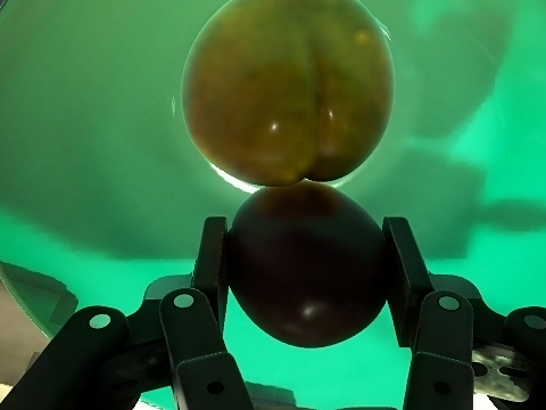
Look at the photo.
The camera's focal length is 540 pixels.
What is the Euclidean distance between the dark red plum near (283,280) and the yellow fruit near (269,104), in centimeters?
4.8 centimeters
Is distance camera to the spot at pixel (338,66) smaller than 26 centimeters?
Yes
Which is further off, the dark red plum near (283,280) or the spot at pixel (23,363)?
The spot at pixel (23,363)
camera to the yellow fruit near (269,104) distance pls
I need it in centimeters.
13.1 centimeters
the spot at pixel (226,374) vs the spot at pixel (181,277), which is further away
The spot at pixel (181,277)
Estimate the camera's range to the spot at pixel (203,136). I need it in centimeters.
14.4 centimeters
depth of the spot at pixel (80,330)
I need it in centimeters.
12.1 centimeters
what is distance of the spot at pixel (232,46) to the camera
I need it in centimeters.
13.4 centimeters
